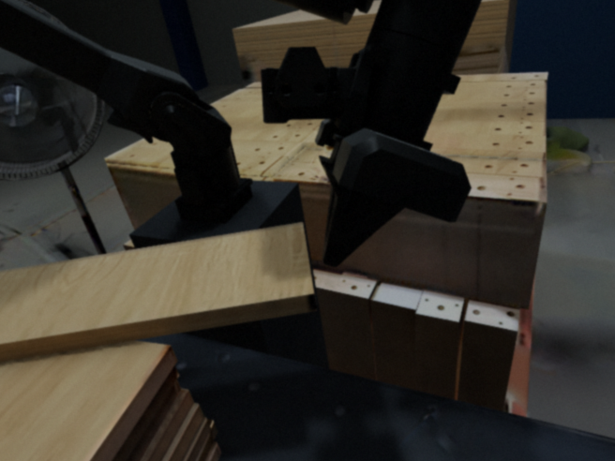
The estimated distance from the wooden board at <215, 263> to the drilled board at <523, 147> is 79.6 centimeters.
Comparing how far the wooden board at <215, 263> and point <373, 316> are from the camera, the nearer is the wooden board at <215, 263>.
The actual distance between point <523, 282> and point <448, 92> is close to 68.9 centimeters.
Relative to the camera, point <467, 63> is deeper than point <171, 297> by 129.2 centimeters.
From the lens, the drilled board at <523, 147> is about 85.8 centimeters away.
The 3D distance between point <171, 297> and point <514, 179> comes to 72.7 centimeters.
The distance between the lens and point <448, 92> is 24.0 centimeters.
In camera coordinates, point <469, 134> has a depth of 95.7 centimeters.
